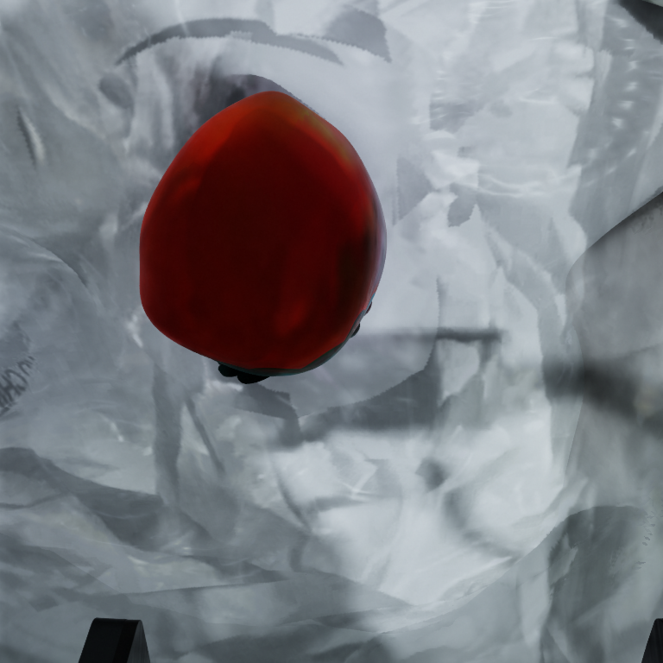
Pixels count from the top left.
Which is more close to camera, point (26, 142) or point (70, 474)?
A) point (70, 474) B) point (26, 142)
B
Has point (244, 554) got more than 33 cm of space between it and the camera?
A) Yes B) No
B
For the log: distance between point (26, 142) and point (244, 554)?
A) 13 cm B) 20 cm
A
